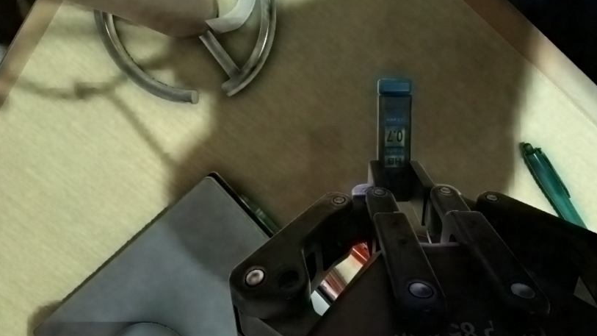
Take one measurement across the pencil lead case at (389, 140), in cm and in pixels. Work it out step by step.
True size ≈ 2.0 cm
Endpoints: (377, 140), (411, 140)
Size in pixels = 411 - 377 = 34 px
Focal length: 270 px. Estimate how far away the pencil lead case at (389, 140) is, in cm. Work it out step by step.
Distance from the camera = focal length × true size / size in pixels = 270 × 2.0 / 34 = 15.9 cm
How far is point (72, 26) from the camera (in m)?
0.212
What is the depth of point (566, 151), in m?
0.206
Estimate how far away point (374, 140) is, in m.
0.213
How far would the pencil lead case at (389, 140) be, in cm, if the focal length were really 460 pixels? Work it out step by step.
Distance from the camera = focal length × true size / size in pixels = 460 × 2.0 / 34 = 27.1 cm
